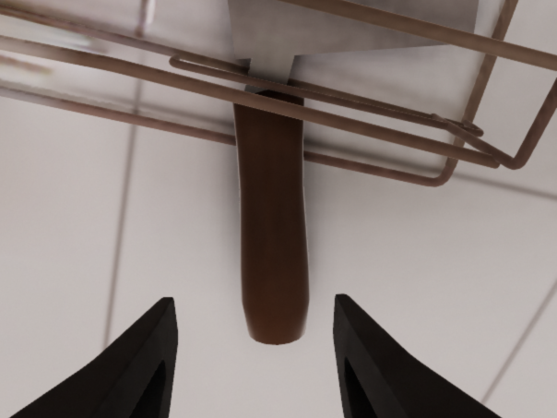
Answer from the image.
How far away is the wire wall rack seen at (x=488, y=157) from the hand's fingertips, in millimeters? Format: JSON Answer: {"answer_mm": 80}
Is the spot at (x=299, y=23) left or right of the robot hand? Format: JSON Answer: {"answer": "right"}
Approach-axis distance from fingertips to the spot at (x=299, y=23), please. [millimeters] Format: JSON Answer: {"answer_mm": 63}
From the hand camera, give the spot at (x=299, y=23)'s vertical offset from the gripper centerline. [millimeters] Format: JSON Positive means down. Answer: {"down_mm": -66}
